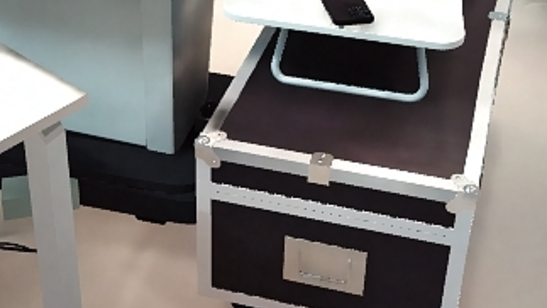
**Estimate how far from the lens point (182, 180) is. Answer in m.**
approx. 2.44 m

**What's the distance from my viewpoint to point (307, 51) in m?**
approx. 2.25 m

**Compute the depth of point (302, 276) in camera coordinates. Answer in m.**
approx. 2.07 m

